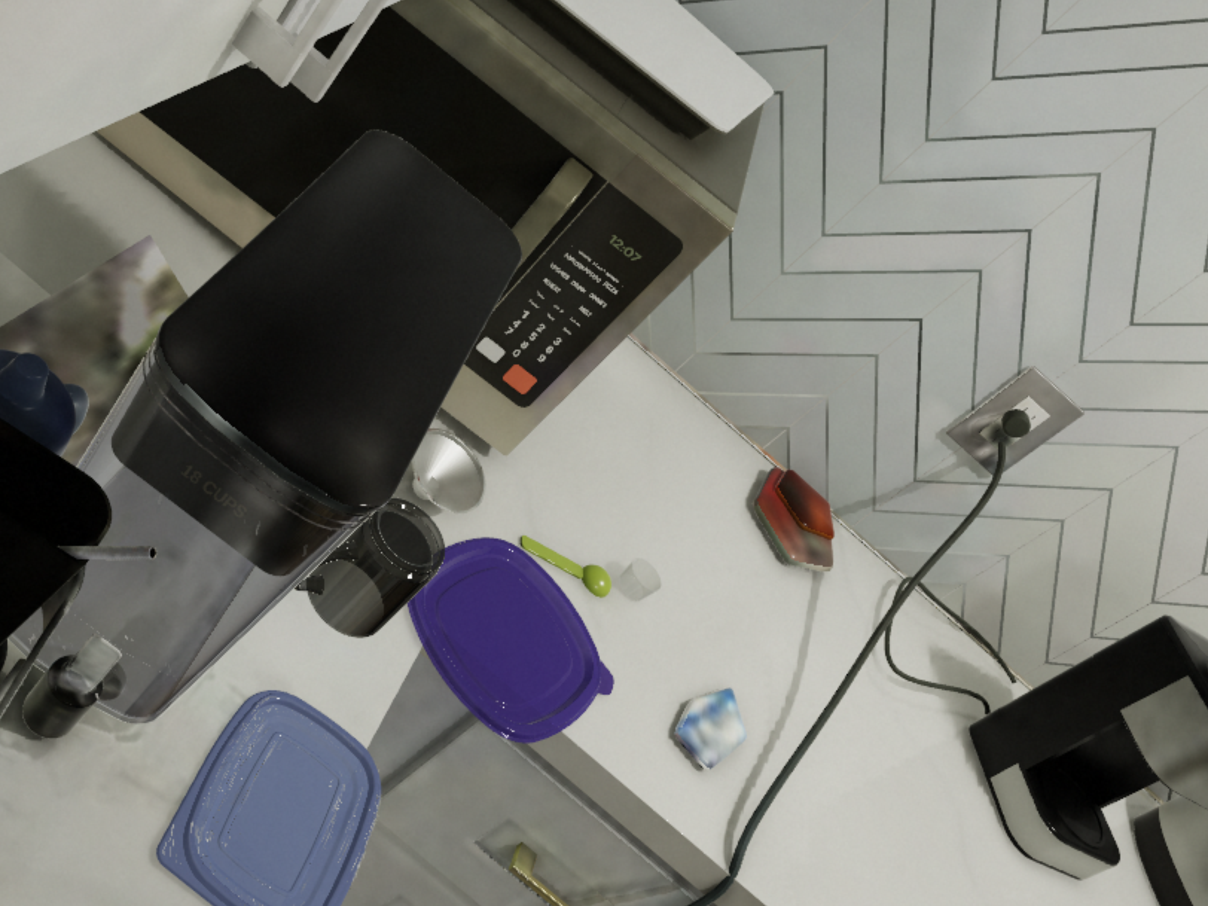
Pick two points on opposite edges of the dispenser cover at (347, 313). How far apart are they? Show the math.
Physical size: about 14.3 cm
Edge pixels: (254, 237), (446, 395)
Size in pixels = sqrt((446 - 254)^2 + (395 - 237)^2) = 249 px
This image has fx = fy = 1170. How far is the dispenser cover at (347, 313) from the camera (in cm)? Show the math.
Distance = focal length * physical size / size in pixels = 1170 * 14.3 / 249 = 67.2 cm
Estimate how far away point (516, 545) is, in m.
1.066
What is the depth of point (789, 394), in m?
1.432
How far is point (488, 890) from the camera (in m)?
1.080
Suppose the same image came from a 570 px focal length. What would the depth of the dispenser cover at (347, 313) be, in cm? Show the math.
Distance = focal length * physical size / size in pixels = 570 * 14.3 / 249 = 32.7 cm
